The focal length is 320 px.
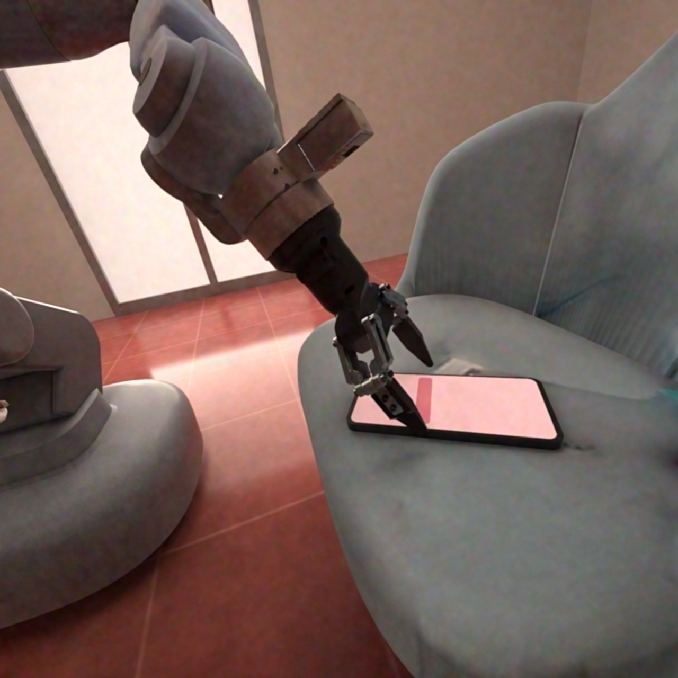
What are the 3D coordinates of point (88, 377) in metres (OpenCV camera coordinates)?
(-0.616, 0.094, 0.792)

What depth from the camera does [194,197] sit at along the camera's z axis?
0.863 feet

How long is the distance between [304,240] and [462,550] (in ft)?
0.757

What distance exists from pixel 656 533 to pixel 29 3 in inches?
30.62

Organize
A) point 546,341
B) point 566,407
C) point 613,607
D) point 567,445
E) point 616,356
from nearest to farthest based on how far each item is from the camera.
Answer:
point 613,607, point 567,445, point 566,407, point 616,356, point 546,341

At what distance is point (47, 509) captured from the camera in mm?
592

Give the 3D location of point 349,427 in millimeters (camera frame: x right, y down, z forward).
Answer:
(10, 83, 303)

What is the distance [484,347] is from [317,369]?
21.0cm

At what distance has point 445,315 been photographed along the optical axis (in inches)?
19.28

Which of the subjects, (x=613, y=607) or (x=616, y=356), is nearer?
(x=613, y=607)

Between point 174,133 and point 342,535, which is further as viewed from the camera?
point 342,535

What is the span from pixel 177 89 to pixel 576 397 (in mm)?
396

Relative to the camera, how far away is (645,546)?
0.618ft

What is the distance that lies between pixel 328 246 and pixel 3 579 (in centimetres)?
81.3

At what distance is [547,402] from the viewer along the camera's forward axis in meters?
0.285

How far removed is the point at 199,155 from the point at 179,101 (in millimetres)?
30

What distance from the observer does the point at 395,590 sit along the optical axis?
7.92 inches

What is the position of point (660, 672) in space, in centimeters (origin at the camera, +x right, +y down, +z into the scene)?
(16.7, 17.3, 16.7)

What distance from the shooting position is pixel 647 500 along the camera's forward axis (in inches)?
8.22

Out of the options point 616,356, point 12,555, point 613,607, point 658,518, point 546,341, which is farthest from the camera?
point 12,555

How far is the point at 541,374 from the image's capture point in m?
0.335

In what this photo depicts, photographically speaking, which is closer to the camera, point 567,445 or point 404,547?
point 404,547

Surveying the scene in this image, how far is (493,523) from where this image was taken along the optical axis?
20.9 cm
